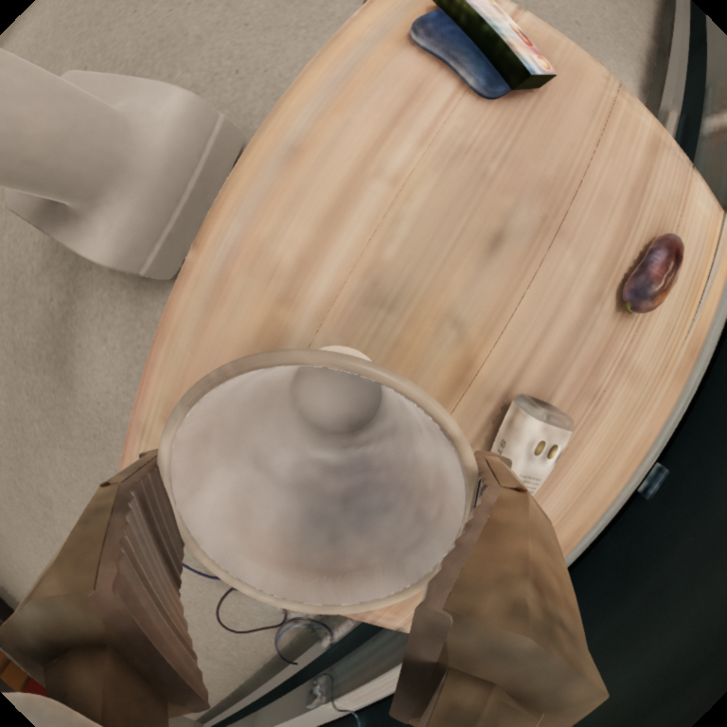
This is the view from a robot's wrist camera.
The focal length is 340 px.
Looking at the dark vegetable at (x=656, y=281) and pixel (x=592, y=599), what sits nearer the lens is the dark vegetable at (x=656, y=281).
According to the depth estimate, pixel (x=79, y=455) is 83 centimeters from the camera.
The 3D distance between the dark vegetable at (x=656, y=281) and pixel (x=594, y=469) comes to 23 centimeters.
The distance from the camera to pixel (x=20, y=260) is 67 centimeters.
